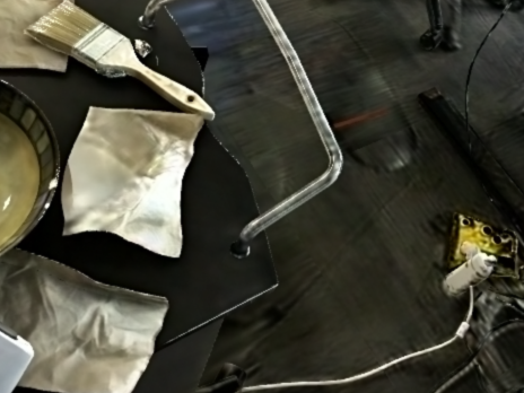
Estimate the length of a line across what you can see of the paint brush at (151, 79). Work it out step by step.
True size ~ 20.5 cm
Edges: (44, 15), (213, 117)
Size in the image = sqrt((213 - 44)**2 + (117 - 15)**2) = 197 px
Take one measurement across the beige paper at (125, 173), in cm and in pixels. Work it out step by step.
True size ~ 10.5 cm
Edges: (66, 163), (181, 184)
Size in the image = sqrt((181 - 66)**2 + (184 - 163)**2) = 117 px
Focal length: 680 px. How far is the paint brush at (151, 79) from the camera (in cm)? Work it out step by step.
Distance from the camera = focal length * true size / size in the image = 680 * 20.5 / 197 = 70.8 cm
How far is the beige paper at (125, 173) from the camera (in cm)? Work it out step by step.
Distance from the camera = focal length * true size / size in the image = 680 * 10.5 / 117 = 61.0 cm
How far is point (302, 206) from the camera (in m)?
1.526
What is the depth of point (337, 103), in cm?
172.1
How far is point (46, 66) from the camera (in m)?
0.678
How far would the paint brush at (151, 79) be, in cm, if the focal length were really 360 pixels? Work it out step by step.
Distance from the camera = focal length * true size / size in the image = 360 * 20.5 / 197 = 37.5 cm
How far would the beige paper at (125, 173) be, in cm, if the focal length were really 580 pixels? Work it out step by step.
Distance from the camera = focal length * true size / size in the image = 580 * 10.5 / 117 = 52.1 cm
